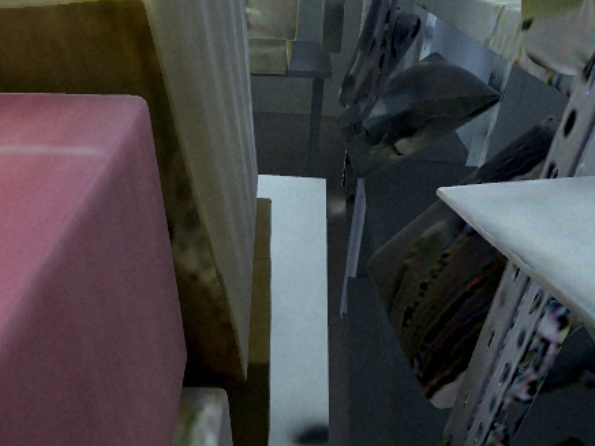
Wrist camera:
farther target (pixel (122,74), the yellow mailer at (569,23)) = yellow mailer at (569,23)
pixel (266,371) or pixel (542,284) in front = pixel (542,284)
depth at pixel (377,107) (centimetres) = 115
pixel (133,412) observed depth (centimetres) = 12
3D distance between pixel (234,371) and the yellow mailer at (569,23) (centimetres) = 20
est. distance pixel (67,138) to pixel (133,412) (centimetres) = 7
